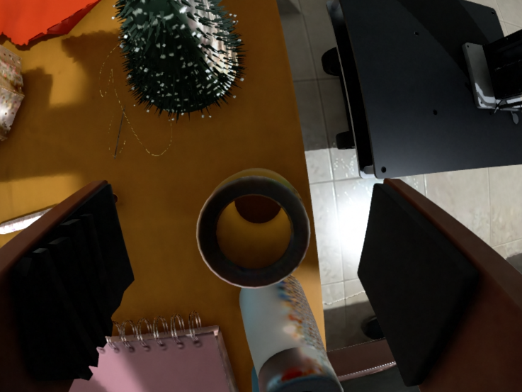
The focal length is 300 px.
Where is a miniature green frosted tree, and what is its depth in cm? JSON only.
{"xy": [187, 61], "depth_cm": 9.2}
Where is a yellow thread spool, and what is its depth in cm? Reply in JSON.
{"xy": [261, 250], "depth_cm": 12.0}
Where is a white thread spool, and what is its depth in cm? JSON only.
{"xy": [283, 381], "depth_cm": 8.9}
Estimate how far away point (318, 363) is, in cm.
9.6
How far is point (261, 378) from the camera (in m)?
0.101
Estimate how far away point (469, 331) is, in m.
0.032
